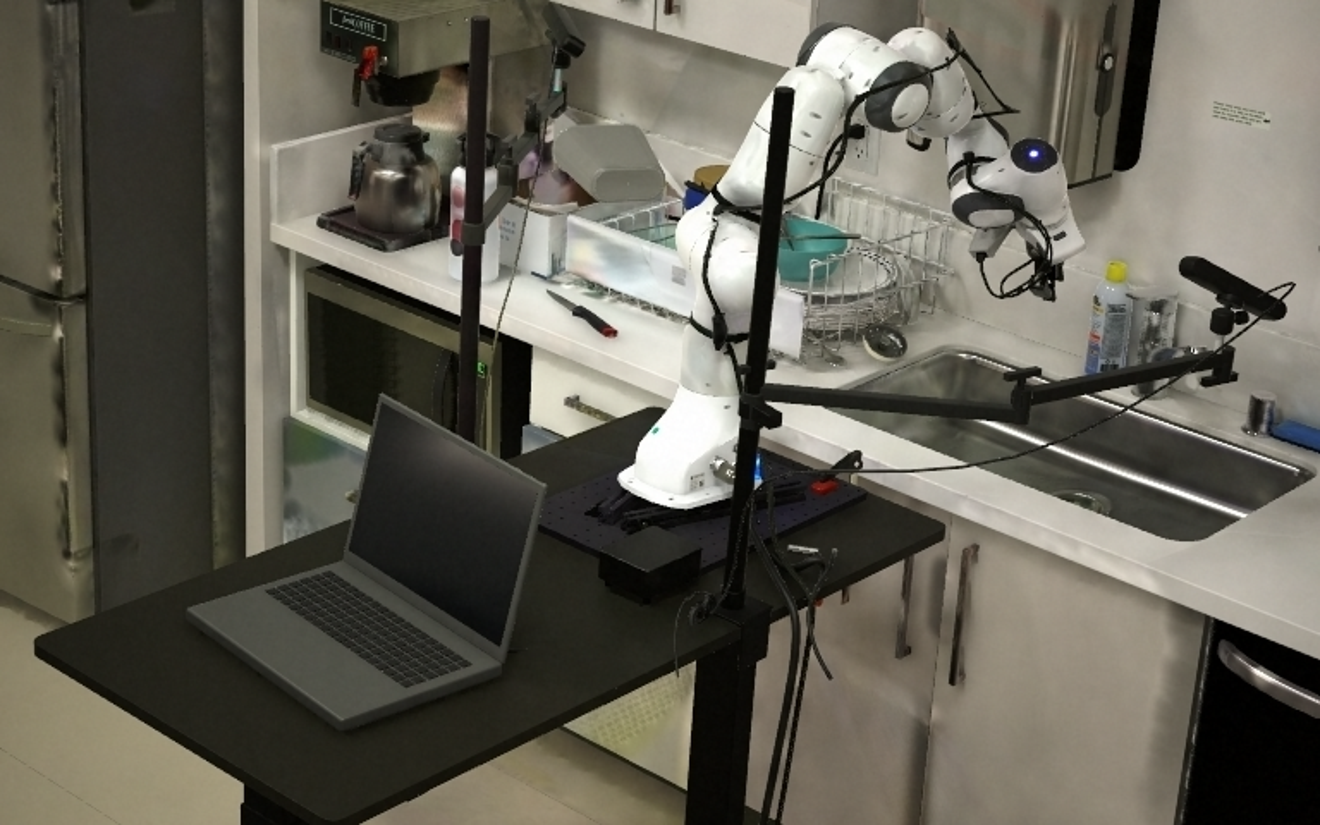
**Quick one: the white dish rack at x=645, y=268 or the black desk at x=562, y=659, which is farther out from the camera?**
white dish rack

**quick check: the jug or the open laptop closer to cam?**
open laptop

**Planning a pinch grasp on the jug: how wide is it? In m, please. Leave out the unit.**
0.17

